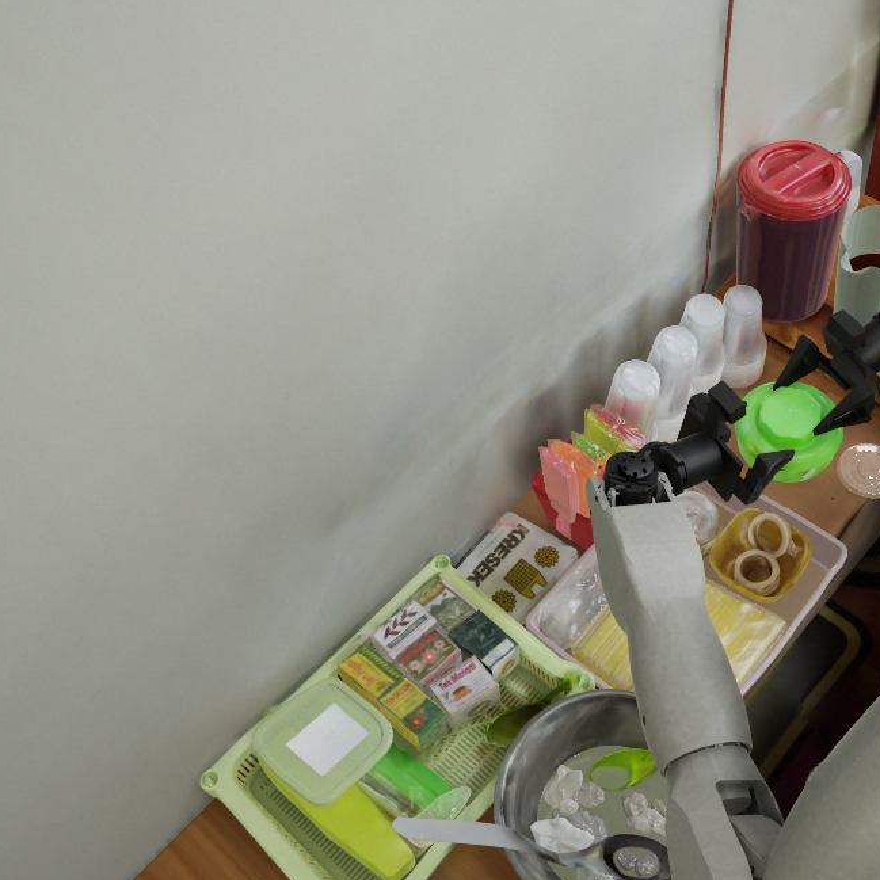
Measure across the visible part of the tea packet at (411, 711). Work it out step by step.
Real size ≈ 8.7 cm
Endpoints: (389, 689), (437, 737)
Size in the image = √((437 − 389)² + (737 − 689)²) = 68 px
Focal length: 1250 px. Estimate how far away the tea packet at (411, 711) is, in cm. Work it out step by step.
Depth = focal length × real size ÷ size in the image = 1250 × 8.7 ÷ 68 = 159.9 cm
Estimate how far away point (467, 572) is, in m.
1.74
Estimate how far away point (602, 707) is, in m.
1.55
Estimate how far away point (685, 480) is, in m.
1.44
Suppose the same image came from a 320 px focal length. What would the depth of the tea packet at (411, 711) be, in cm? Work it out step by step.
Depth = focal length × real size ÷ size in the image = 320 × 8.7 ÷ 68 = 40.9 cm
